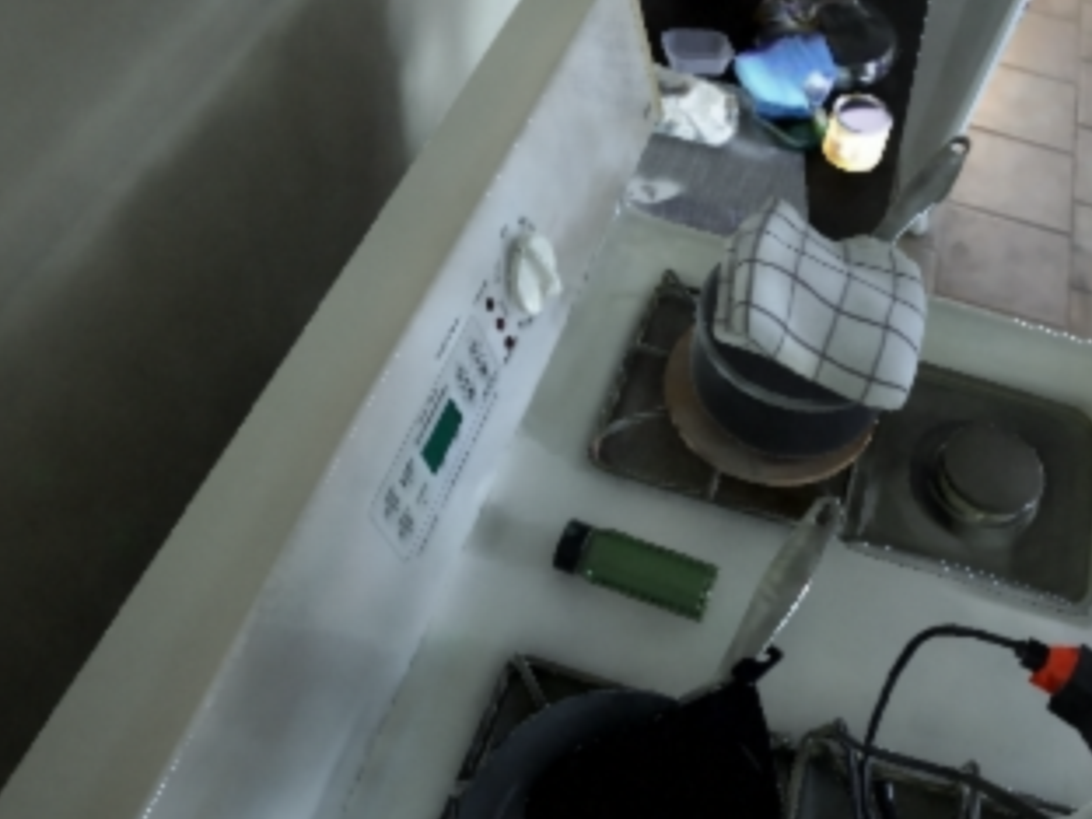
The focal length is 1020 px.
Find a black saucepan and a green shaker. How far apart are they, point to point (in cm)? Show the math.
Black saucepan: at (834, 432), depth ≈ 78.0 cm
Green shaker: at (673, 579), depth ≈ 75.3 cm
Gap in the image plane ≈ 16.3 cm
Depth gap = 78.0 - 75.3 = 2.7 cm
Straight-line distance = √(gap in the image plane² + depth gap²) = √(16.3² + 2.7²) = 16.5 cm
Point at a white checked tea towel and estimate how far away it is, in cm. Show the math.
Pixel: (859, 320)
Edges: (721, 259), (920, 342)
Size in pixels = √((920 - 721)² + (342 - 259)²) = 216 px
Actual size ≈ 15.7 cm
Depth = focal length × actual size / size in pixels = 1020 × 15.7 / 216 = 74.1 cm
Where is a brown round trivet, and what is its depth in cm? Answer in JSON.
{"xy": [708, 442], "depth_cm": 81.9}
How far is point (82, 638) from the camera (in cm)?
71.0
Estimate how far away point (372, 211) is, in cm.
99.8
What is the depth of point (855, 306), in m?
0.737
